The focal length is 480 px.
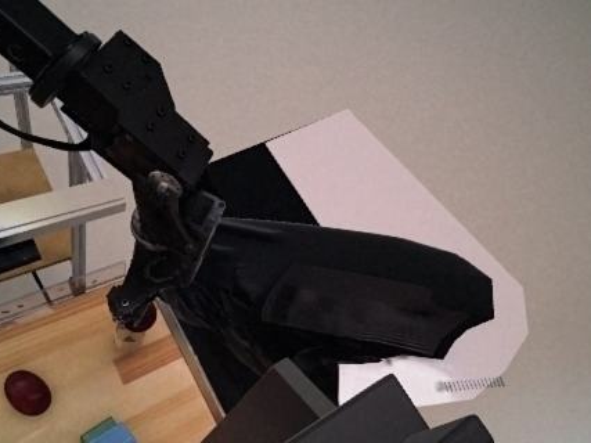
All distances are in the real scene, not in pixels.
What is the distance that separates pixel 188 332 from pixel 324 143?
1.370ft

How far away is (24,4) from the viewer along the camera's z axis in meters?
0.23

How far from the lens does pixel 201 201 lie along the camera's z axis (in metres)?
0.31

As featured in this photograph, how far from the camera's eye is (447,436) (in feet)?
0.41

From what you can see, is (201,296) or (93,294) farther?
(201,296)

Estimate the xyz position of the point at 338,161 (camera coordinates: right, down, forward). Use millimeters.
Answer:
(73, -103, 831)

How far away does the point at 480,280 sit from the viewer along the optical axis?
0.77 metres

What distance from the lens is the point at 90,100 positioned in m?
0.25

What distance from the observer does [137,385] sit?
1.567 ft

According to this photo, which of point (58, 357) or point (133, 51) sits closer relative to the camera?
point (133, 51)

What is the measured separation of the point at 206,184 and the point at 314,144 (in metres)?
0.54

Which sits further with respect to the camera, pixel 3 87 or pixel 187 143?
pixel 3 87

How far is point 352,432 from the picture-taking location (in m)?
0.15

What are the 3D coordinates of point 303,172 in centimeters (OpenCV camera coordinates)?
(1.3, -8.0, 78.8)

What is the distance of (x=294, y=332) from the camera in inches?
23.38

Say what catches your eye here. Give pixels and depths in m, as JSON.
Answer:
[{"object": "short bare wood cylinder", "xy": [130, 346], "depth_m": 0.478}, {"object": "dark red egg", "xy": [28, 400], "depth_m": 0.425}]

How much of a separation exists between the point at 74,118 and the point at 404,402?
21.9cm

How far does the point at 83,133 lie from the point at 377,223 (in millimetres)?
456
